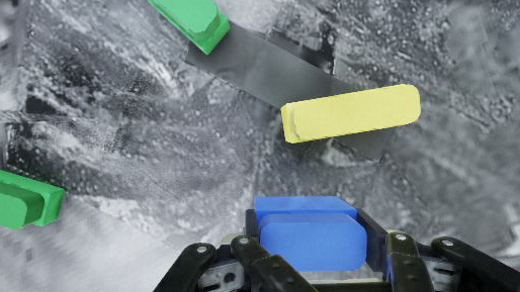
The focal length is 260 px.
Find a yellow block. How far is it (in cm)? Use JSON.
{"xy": [304, 120], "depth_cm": 18.2}
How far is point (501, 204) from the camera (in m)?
0.252
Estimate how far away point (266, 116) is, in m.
0.237
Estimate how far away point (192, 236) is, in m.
0.249
